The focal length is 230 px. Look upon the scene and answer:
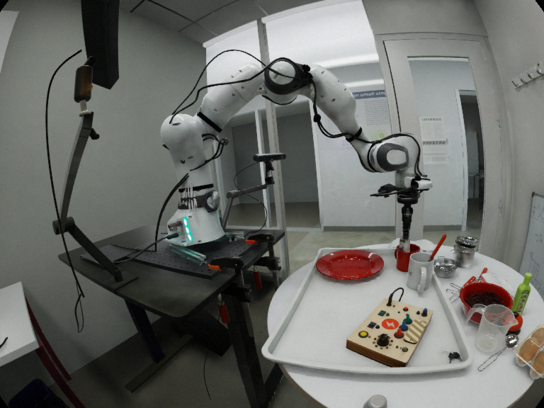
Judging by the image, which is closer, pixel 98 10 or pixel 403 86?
pixel 98 10

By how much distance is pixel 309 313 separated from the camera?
1.875ft

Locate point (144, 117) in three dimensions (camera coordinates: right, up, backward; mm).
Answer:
(-1033, 705, -1577)

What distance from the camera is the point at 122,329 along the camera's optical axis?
1.305 m

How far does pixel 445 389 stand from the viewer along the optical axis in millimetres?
229

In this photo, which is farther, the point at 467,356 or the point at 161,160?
the point at 161,160

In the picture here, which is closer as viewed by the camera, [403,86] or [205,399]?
[205,399]

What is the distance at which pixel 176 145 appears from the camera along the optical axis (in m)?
0.570

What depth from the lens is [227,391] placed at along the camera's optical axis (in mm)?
945

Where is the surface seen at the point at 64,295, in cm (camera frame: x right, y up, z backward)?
(-131.4, -57.7, -95.0)

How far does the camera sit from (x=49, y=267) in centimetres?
88.8

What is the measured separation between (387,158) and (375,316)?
1.433ft

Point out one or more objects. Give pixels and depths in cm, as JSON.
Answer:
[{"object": "wooden switch board", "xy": [399, 338], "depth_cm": 37.1}, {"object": "red bowl", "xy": [463, 294], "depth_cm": 42.6}, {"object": "red plate", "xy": [360, 264], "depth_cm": 81.2}, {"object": "white mug", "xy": [416, 273], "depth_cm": 56.3}, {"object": "clear measuring cup", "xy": [491, 336], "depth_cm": 24.8}]

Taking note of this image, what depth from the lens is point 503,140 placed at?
110.8cm

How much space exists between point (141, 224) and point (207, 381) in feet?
3.992

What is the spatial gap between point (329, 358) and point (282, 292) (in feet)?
1.054

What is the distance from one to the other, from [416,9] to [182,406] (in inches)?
126.24

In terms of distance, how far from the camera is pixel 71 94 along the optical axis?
978 millimetres
